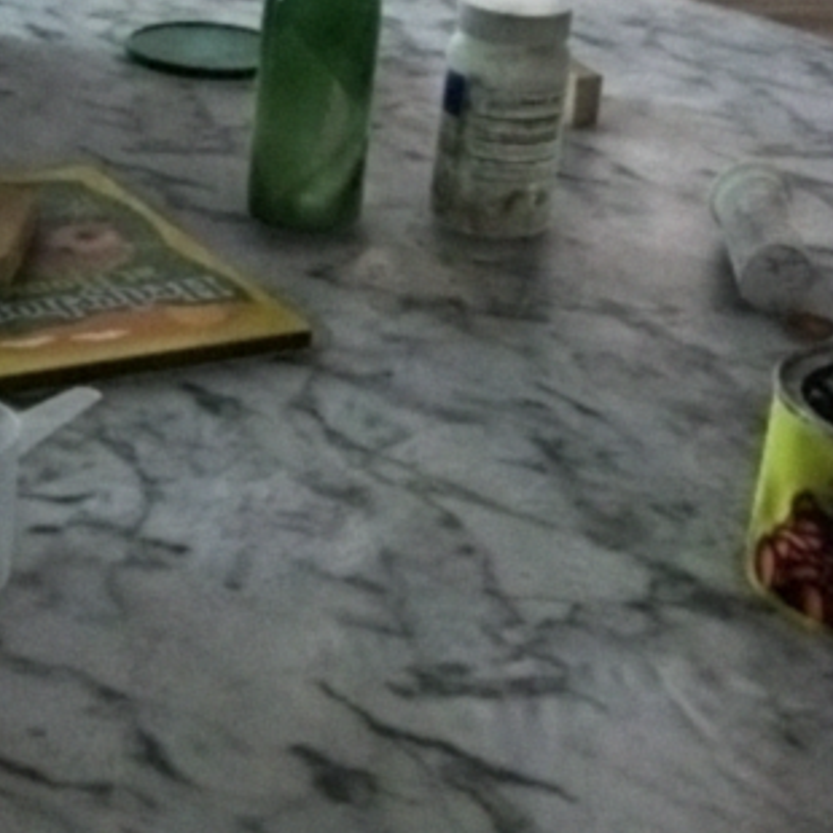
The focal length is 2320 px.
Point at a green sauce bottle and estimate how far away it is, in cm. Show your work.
Position in the image: (331, 14)
Opposite edges: (260, 23), (381, 34)
Size in pixels = √((381 - 260)² + (34 - 23)²) = 121 px
Real size ≈ 4.8 cm
Depth = focal length · real size / size in pixels = 2320 · 4.8 / 121 = 92.0 cm
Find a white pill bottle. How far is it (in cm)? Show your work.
Position in the image: (514, 194)
Opposite edges: (486, 236), (510, 46)
Size in pixels = √((510 - 486)² + (236 - 46)²) = 192 px
Real size ≈ 8.0 cm
Depth = focal length · real size / size in pixels = 2320 · 8.0 / 192 = 96.7 cm
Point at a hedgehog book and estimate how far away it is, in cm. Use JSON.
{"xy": [49, 329], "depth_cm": 82.4}
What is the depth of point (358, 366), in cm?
83.1
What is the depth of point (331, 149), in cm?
93.4
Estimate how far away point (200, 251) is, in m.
0.904
